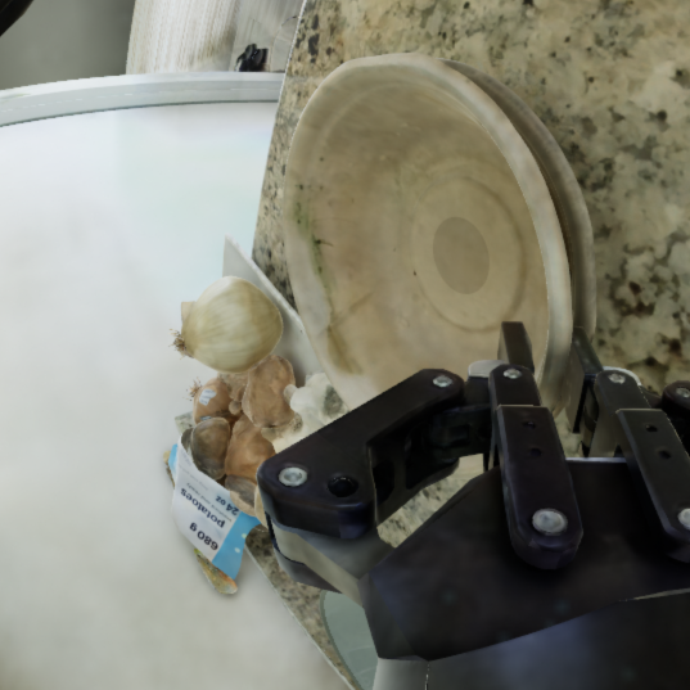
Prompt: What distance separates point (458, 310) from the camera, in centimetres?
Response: roughly 26.1 centimetres

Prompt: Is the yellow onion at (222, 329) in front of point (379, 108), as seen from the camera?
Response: nope

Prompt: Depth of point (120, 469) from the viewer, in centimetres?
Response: roughly 56.9 centimetres

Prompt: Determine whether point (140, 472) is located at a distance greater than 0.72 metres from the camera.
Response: nope

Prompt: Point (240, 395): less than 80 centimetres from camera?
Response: yep

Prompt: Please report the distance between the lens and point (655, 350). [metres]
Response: roughly 0.185 metres

